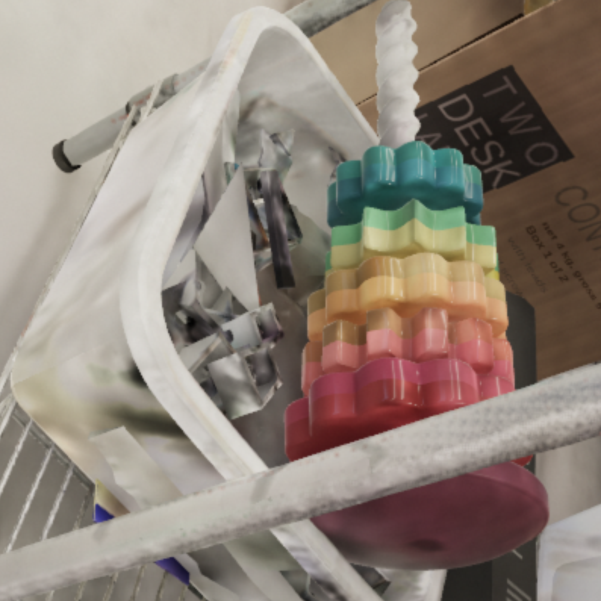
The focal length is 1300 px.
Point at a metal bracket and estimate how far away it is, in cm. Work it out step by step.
Location: (230, 382)
Endpoints: (237, 353), (258, 409)
Span in the image = sqrt((258 - 237)^2 + (409 - 353)^2) = 60 px
Actual span ≈ 3.3 cm
Depth = focal length * actual span / span in the image = 1300 * 3.3 / 60 = 71.5 cm
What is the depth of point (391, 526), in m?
0.72
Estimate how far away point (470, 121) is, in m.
1.29
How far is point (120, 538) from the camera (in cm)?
61.3
